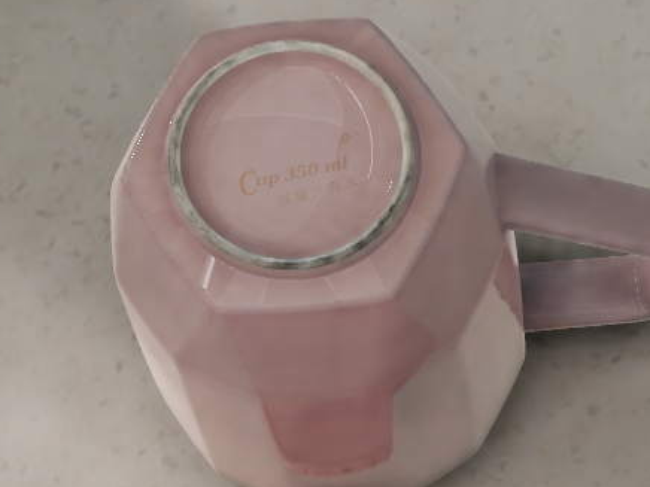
[request] What is the distance between the camera and point 75,468?
[reply] 0.552 meters.
[request] The pink mug at 282,277 vs point 597,431: is the first one farther from the camera? (yes/no)
[reply] No.
[request] Need depth of point 166,271 from the camera.
[reply] 0.455 meters.
[request] distance camera point 330,163
[reply] 0.454 meters.
[request] If I'm looking through this camera, how far away is point 191,252?
[reply] 0.449 meters.
